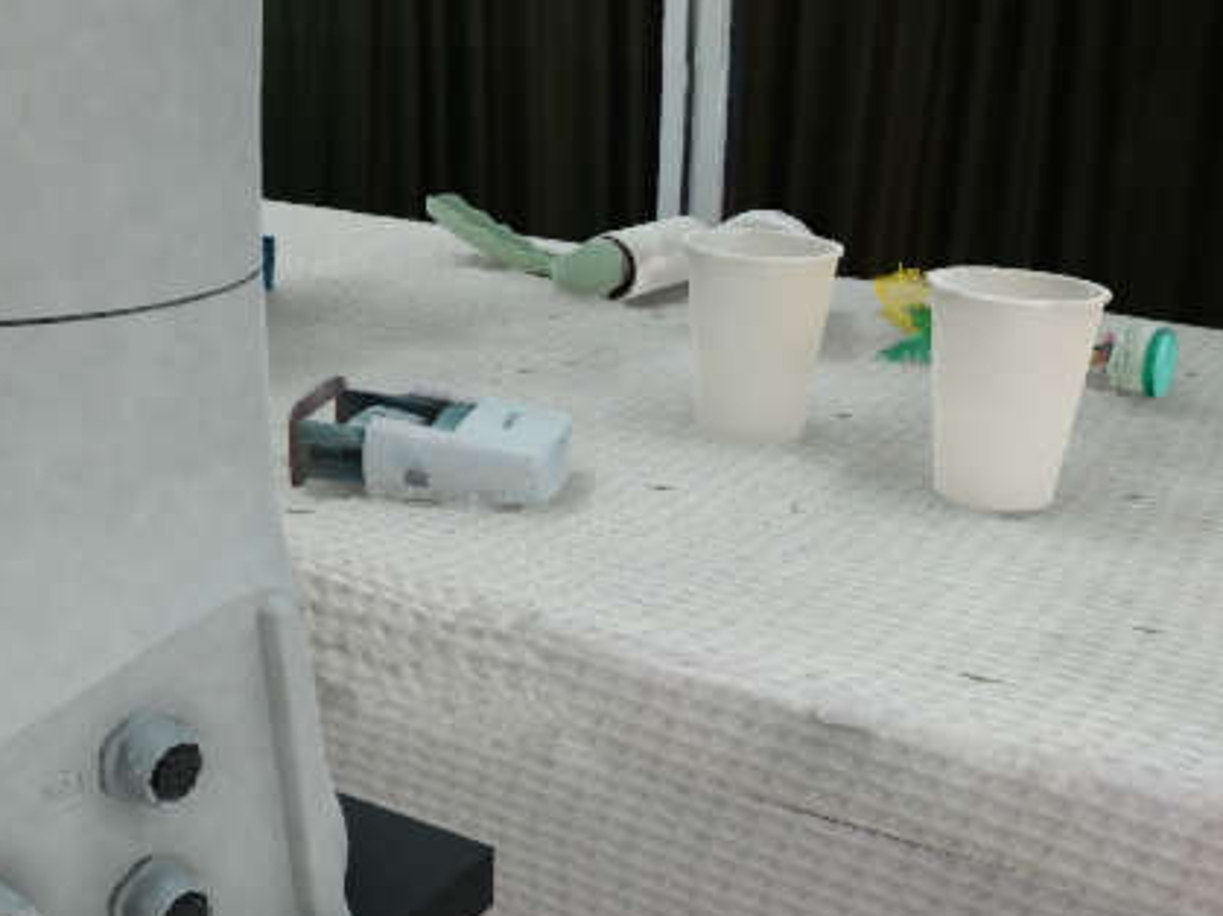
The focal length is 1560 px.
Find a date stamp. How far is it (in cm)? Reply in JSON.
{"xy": [477, 430], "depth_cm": 62.0}
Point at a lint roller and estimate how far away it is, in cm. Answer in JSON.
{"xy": [643, 261], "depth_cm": 97.8}
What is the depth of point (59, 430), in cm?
26.7
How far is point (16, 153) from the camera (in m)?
0.252
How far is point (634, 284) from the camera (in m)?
0.976
